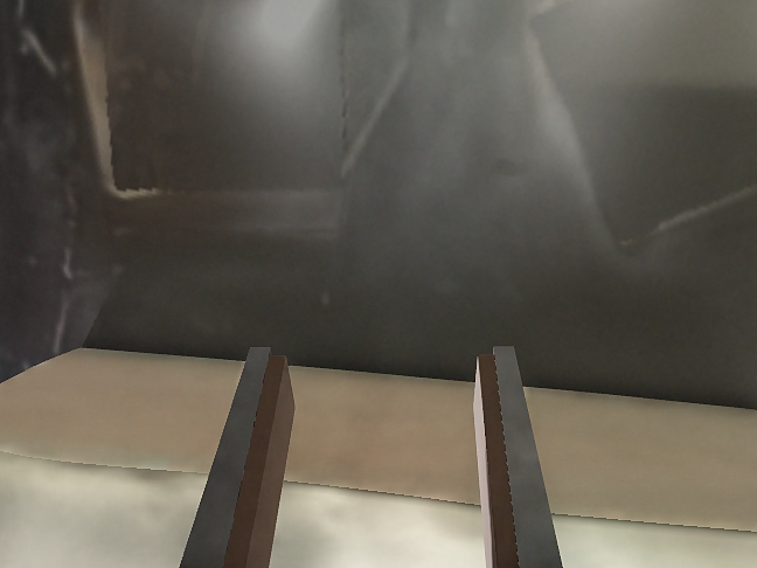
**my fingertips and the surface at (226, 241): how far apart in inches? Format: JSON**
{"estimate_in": 5.6}

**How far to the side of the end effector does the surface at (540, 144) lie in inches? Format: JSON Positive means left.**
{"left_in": -1.8}

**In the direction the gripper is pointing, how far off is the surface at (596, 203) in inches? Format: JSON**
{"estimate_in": 4.1}

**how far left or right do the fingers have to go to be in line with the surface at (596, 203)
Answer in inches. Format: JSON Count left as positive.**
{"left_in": -2.6}

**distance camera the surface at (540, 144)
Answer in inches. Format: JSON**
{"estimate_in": 9.0}

